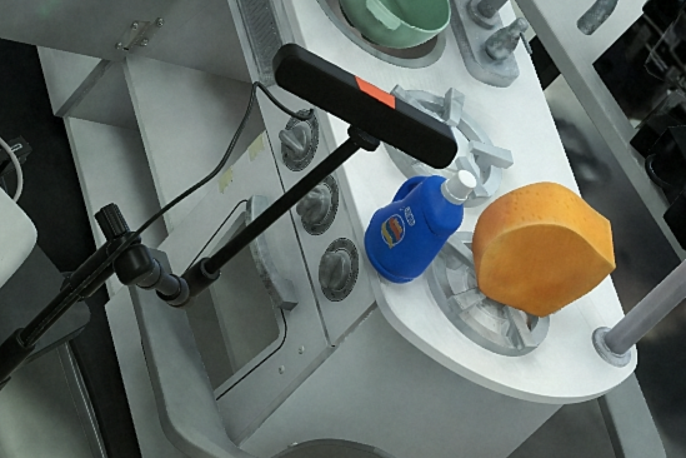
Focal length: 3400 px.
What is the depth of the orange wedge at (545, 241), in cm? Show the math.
Real size ≈ 12.2 cm
Endpoints: (489, 299), (585, 202)
Size in pixels = √((585 - 489)² + (299 - 202)²) = 136 px
Depth = focal length · real size / size in pixels = 3400 · 12.2 / 136 = 305.0 cm
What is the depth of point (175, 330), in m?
3.220
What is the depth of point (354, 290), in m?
3.077
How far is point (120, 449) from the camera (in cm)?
338.7
